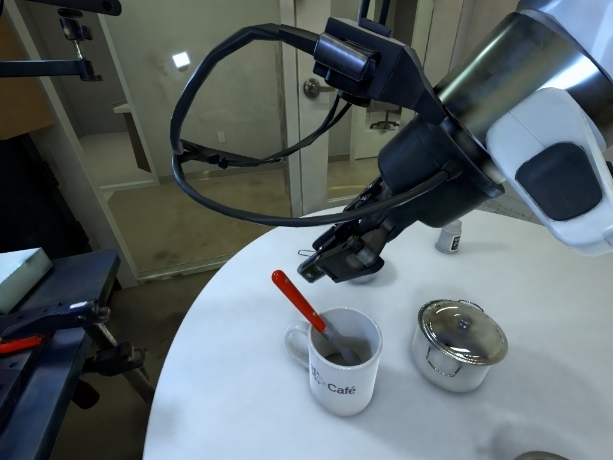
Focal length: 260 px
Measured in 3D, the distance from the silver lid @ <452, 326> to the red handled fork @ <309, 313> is eighteen centimetres.
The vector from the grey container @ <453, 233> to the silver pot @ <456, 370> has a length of thirty-three centimetres.
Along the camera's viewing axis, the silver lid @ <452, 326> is thirty-two centimetres out.
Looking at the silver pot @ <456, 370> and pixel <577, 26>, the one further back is the silver pot @ <456, 370>.
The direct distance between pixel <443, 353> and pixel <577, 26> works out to thirty-one centimetres.
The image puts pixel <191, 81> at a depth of twelve centimetres.
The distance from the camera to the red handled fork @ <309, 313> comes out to thirty centimetres.
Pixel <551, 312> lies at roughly forty-three centimetres from the camera.
